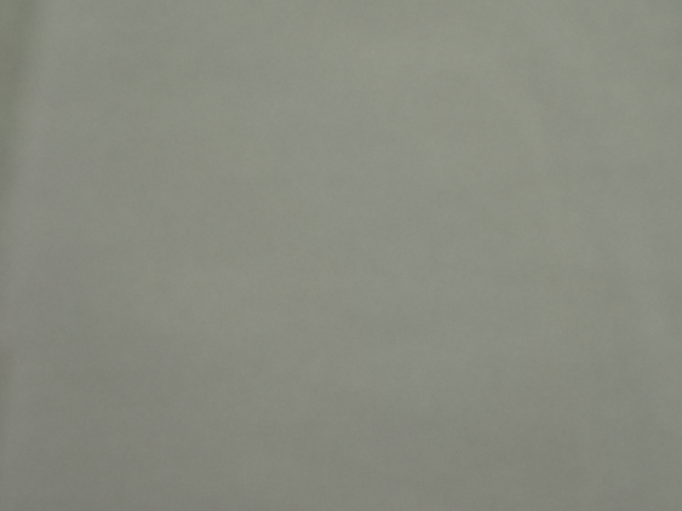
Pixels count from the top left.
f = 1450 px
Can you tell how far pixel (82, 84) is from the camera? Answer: 4.9 in
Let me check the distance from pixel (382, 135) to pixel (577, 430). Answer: 1.2 in
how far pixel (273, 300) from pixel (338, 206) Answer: 0.4 in
